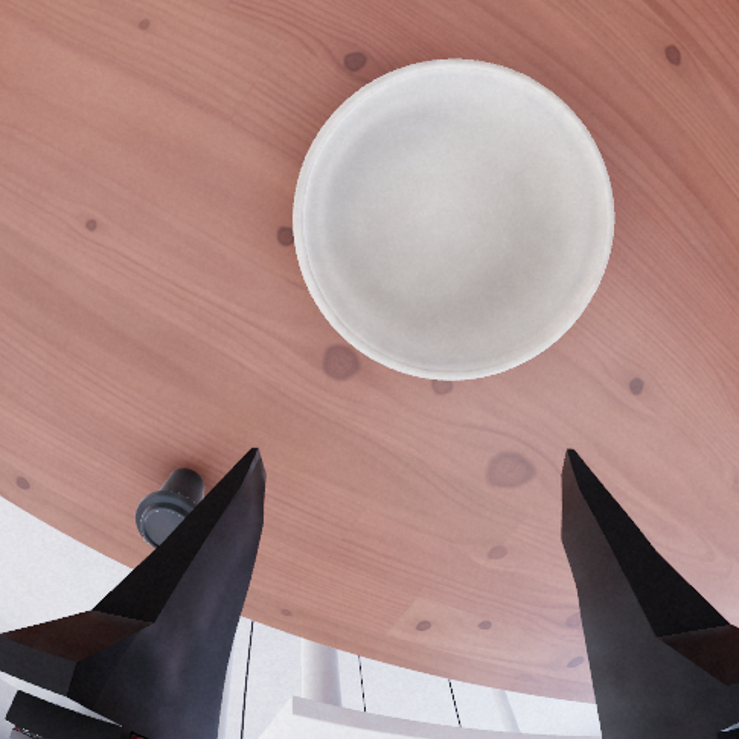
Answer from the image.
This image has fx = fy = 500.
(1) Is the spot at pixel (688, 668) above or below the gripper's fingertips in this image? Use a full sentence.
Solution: The spot at pixel (688, 668) appears below the gripper's fingertips in the image.
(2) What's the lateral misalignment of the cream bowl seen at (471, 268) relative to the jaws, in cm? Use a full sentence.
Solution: In the left-right direction, the cream bowl seen at (471, 268) is displaced from the claw by 2.2 cm right.
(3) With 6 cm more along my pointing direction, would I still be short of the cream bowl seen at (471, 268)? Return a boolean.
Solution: True
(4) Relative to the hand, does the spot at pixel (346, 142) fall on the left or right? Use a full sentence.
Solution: With respect to the fingers, the spot at pixel (346, 142) is located on the left.
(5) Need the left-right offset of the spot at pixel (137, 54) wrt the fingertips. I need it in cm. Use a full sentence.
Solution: The side offset from the fingertips to the spot at pixel (137, 54) works out to 12.9 cm left.
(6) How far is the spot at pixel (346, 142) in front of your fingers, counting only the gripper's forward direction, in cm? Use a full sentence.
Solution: Along the tool axis, the spot at pixel (346, 142) sits beyond the tool tip by 10.6 cm.
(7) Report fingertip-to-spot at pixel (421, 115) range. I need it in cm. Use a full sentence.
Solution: The gap between the jaw tips and the spot at pixel (421, 115) is about 14.5 cm.
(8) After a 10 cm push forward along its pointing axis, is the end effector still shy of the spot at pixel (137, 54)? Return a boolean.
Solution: True
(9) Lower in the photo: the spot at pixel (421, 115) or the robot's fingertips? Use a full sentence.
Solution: The robot's fingertips are lower in the photo.
